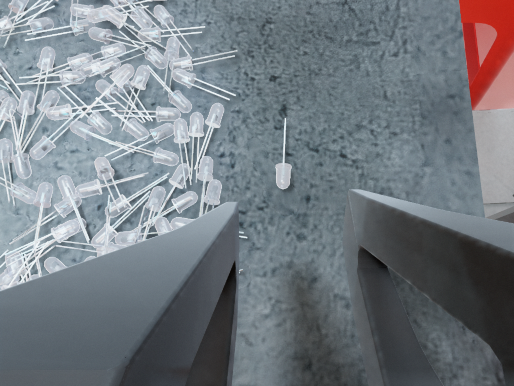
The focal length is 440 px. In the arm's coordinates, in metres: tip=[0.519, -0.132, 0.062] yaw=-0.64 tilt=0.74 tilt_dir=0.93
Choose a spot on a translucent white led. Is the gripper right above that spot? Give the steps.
Translucent white led: at (284, 180)
Going straight down, the gripper lands at: (279, 252)
Error right in the picture ≈ 0.002 m
Error up in the picture ≈ 0.024 m
Picture right, in the arm's axes = (cos(yaw), sin(yaw)) = (cos(-0.64), sin(-0.64)) = (0.802, -0.597)
Picture up, in the arm's axes = (-sin(yaw), cos(yaw)) = (0.597, 0.802)
Move = error right * picture right + error up * picture up = 0.002 * (0.802, -0.597) + 0.024 * (0.597, 0.802) = (0.016, 0.018) m
New position = tip + move = (0.519, -0.132) + (0.016, 0.018) = (0.535, -0.114) m
Distance to move = sqrt(0.016^2 + 0.018^2) = 0.024 m
Lined up (within 0.02 m)? 0.024 >= 0.02, so no
